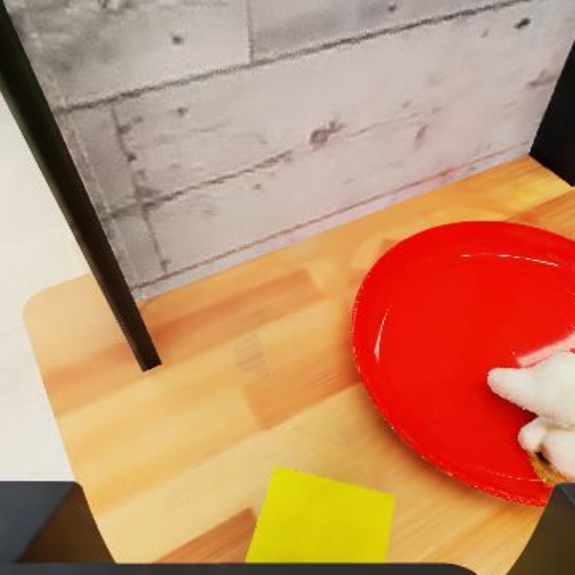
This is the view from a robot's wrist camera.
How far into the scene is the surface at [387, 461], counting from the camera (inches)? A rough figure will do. It's roughly 9 inches from the lens.
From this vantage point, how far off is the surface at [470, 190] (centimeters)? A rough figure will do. 37 centimeters or so.
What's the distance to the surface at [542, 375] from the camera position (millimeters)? About 214 millimeters.
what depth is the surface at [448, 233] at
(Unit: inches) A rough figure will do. Approximately 12 inches.
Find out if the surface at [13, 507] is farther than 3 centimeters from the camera yes
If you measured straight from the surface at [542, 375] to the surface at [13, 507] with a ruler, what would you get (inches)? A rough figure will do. I'd say 9 inches.
